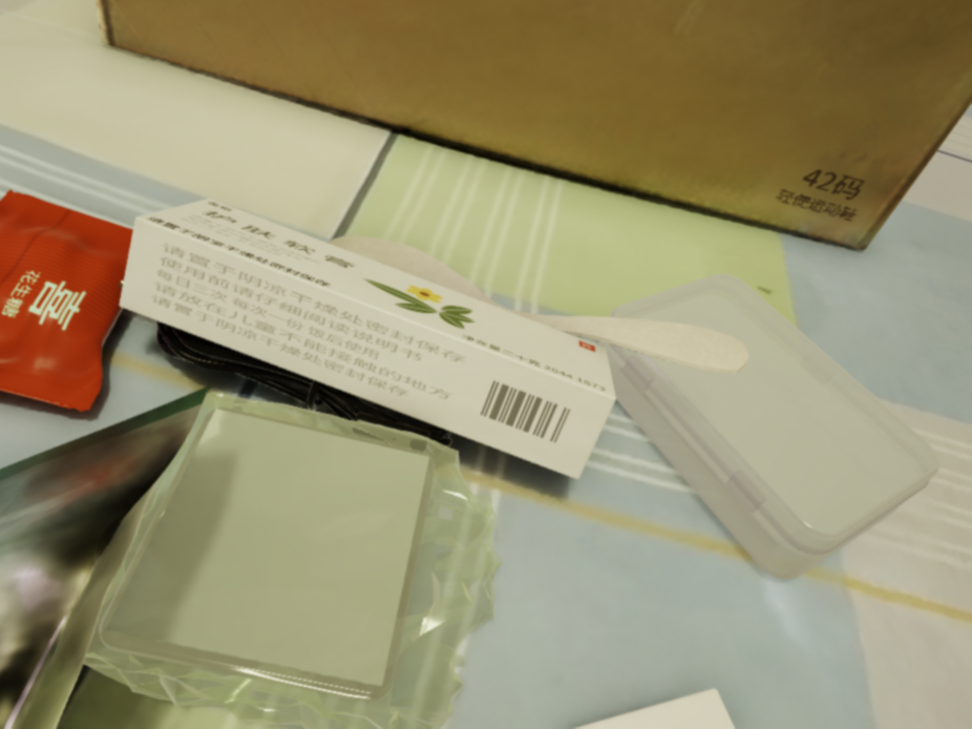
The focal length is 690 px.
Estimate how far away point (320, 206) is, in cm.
25.5
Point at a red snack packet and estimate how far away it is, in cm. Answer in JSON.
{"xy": [51, 304], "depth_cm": 17.7}
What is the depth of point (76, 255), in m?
0.190
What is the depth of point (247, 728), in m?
0.140
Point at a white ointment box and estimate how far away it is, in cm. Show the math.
Location: (396, 363)
Endpoints: (131, 239), (606, 419)
Apparent size = sqrt((606 - 131)**2 + (419 - 239)**2) = 508 px
Physical size ~ 12.5 cm
Depth = focal length * physical size / apparent size = 690 * 12.5 / 508 = 17.0 cm
